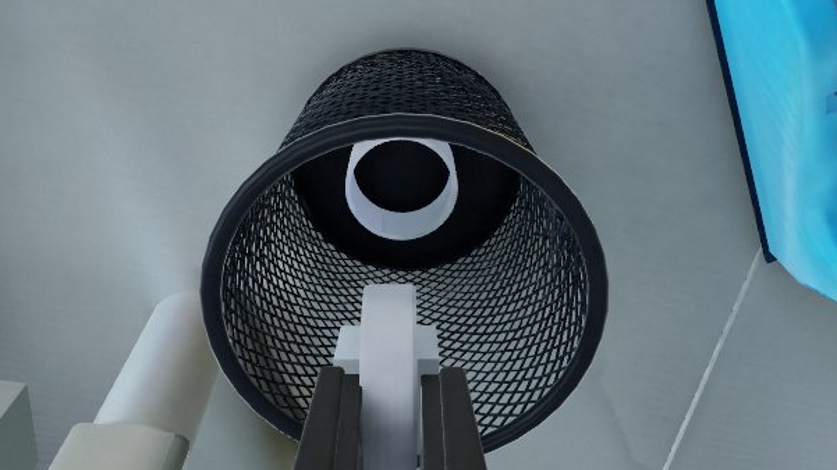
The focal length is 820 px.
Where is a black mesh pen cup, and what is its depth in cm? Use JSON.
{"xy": [481, 157], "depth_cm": 26.3}
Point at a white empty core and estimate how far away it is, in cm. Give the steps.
Location: (373, 219)
Edges: (345, 189), (457, 189)
Apparent size = 457 - 345 = 112 px
True size ~ 3.4 cm
Distance from the camera = focal length * true size / apparent size = 820 * 3.4 / 112 = 24.9 cm
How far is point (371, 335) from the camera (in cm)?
13.3
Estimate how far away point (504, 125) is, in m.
0.197
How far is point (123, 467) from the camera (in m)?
0.208
